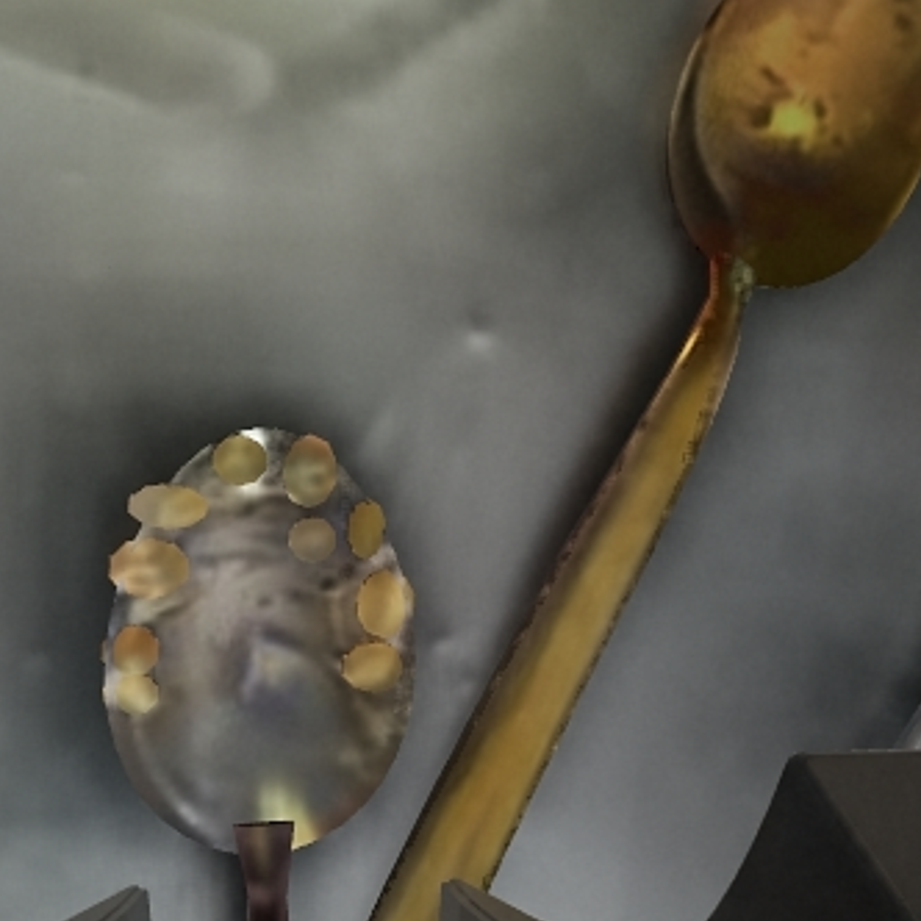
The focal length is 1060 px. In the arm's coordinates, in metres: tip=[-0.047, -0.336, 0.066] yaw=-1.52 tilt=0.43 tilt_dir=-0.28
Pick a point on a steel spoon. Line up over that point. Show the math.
Steel spoon: pixel (312, 647)
Where the gripper would land: (277, 846)
Gap right in the picture ≈ 0.006 m
Gap up in the picture ≈ 0.033 m
Picture right, in the arm's axes = (cos(yaw), sin(yaw)) = (cos(-1.52), sin(-1.52)) = (0.051, -0.999)
Picture up, in the arm's axes = (-sin(yaw), cos(yaw)) = (0.999, 0.051)
Move = gap right * picture right + gap up * picture up = 0.006 * (0.051, -0.999) + 0.033 * (0.999, 0.051) = (0.033, -0.004) m
Goal = tip + move = (-0.047, -0.336) + (0.033, -0.004) = (-0.014, -0.340) m
Distance to move = sqrt(0.033^2 + (-0.004)^2) = 0.033 m
Lined up to begin with (within 0.02 m)? 0.033 >= 0.02, so no
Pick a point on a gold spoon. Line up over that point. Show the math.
Gold spoon: pixel (797, 73)
Where the gripper would land: (277, 846)
Gap right in the picture ≈ 0.091 m
Gap up in the picture ≈ 0.127 m
Picture right, in the arm's axes = (cos(yaw), sin(yaw)) = (cos(-1.52), sin(-1.52)) = (0.051, -0.999)
Picture up, in the arm's axes = (-sin(yaw), cos(yaw)) = (0.999, 0.051)
Move = gap right * picture right + gap up * picture up = 0.091 * (0.051, -0.999) + 0.127 * (0.999, 0.051) = (0.132, -0.084) m
Goal = tip + move = (-0.047, -0.336) + (0.132, -0.084) = (0.085, -0.420) m
Distance to move = sqrt(0.132^2 + (-0.084)^2) = 0.156 m
Lined up to begin with (within 0.02 m)? 0.156 >= 0.02, so no
